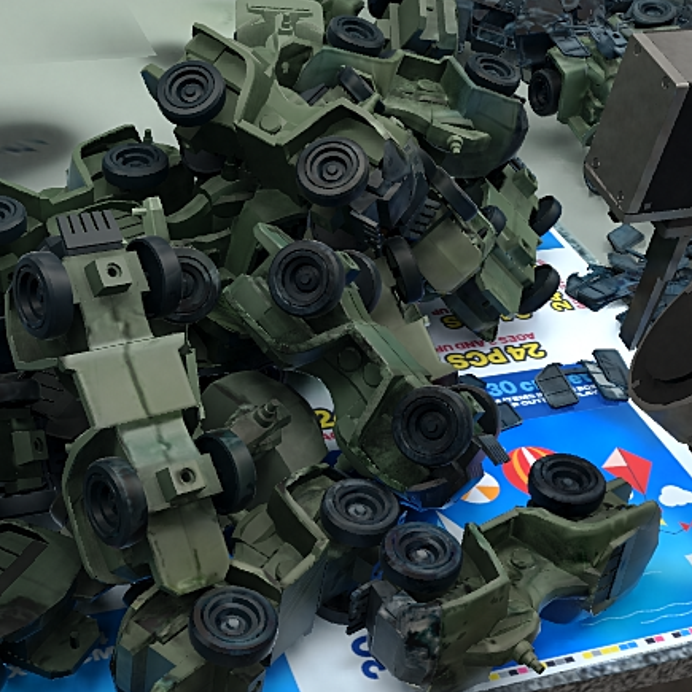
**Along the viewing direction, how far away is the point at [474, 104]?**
approximately 0.974m

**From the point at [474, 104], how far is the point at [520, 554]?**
approximately 0.390m

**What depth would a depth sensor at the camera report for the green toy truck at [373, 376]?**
approximately 0.739m

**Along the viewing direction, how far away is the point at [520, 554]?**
approximately 0.726m

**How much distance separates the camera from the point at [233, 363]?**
approximately 0.850m

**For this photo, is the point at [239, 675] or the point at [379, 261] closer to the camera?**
the point at [239, 675]

